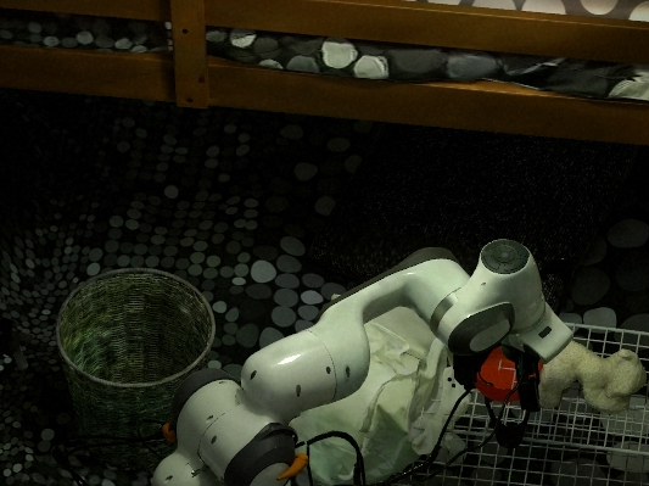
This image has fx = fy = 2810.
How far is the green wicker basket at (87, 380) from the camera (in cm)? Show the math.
True span: about 26.1 cm
Edges: (63, 368), (215, 331)
Span in pixels = sqrt((215 - 63)^2 + (368 - 331)^2) = 156 px
Depth = focal length * true span / span in pixels = 2810 * 26.1 / 156 = 470.1 cm
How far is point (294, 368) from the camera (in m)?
3.900
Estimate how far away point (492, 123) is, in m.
4.499
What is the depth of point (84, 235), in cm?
520.6
